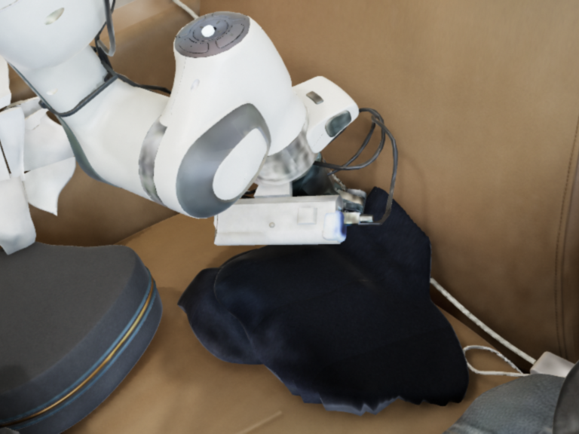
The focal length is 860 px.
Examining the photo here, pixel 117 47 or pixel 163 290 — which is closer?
pixel 163 290

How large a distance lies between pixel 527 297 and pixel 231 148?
13.29 inches

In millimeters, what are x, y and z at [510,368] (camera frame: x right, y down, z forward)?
(224, 153, 874)

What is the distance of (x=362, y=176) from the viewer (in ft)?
3.117

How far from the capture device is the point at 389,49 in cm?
86.5

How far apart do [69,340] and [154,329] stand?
0.111 metres

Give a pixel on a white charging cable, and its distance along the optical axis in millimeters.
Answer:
(491, 350), 881 millimeters

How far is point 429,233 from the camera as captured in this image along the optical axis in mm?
907

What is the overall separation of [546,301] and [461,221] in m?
0.111

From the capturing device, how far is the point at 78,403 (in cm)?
83.8

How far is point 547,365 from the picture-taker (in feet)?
2.842

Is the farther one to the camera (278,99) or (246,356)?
(246,356)

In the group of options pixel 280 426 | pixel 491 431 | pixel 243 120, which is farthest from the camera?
pixel 280 426

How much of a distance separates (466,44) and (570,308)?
10.78 inches

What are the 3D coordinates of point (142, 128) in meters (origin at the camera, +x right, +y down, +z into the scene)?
(-0.128, -0.078, 0.751)

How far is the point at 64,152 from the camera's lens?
1010 millimetres

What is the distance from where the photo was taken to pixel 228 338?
0.848 metres

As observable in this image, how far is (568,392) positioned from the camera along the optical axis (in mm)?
597
